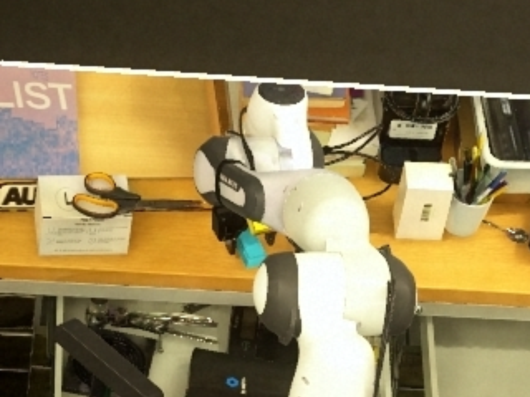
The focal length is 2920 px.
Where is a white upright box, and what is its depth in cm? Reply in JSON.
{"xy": [429, 200], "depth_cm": 449.8}
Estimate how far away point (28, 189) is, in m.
4.41
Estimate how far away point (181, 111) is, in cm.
463.9
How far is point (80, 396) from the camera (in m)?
4.45
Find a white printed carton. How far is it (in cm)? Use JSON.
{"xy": [90, 237], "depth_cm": 439.7}
